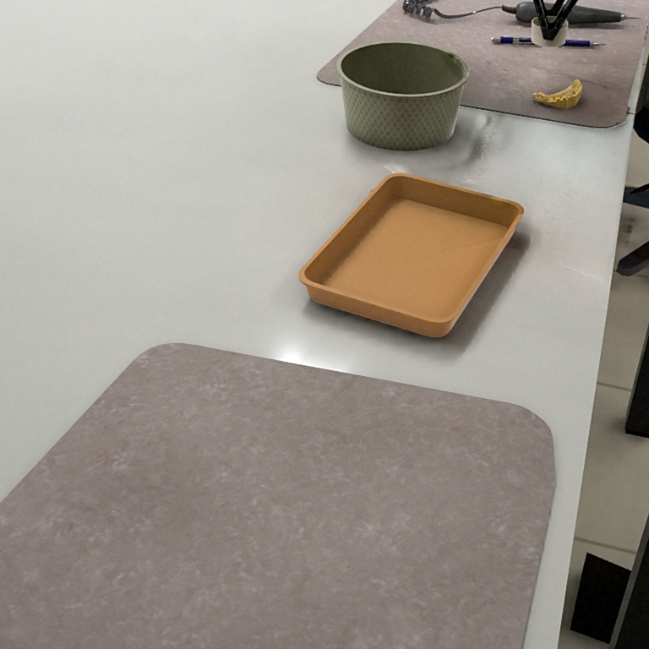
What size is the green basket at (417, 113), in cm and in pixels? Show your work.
True size: about 13.4 cm
Edge pixels: (342, 95), (461, 95)
Size in the image = 461 - 342 = 119 px
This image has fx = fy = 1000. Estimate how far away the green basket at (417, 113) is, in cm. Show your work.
Depth = focal length * true size / size in the image = 1000 * 13.4 / 119 = 112.6 cm
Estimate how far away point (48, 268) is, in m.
0.92
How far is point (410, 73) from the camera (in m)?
1.21
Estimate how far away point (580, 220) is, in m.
1.04
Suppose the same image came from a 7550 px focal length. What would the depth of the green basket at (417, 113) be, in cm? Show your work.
Depth = focal length * true size / size in the image = 7550 * 13.4 / 119 = 850.2 cm
